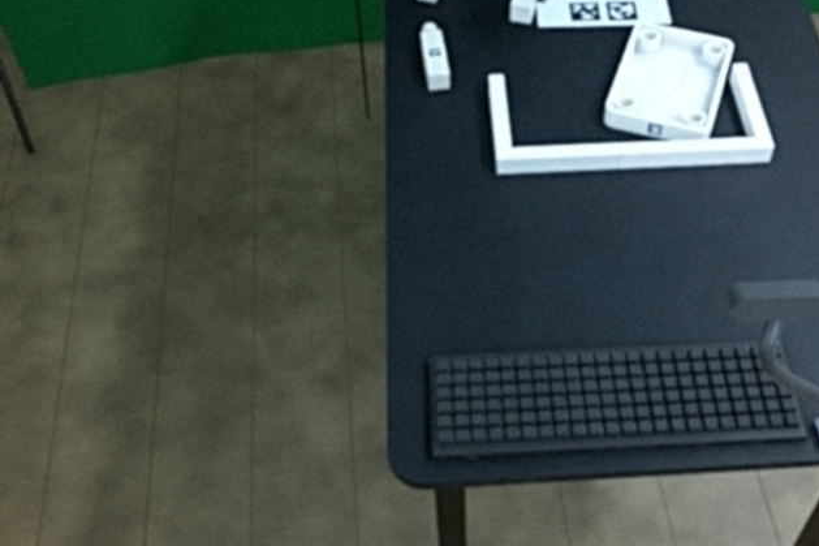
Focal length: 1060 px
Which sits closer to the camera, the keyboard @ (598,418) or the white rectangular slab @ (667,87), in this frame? keyboard
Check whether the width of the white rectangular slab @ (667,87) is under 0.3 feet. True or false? False.
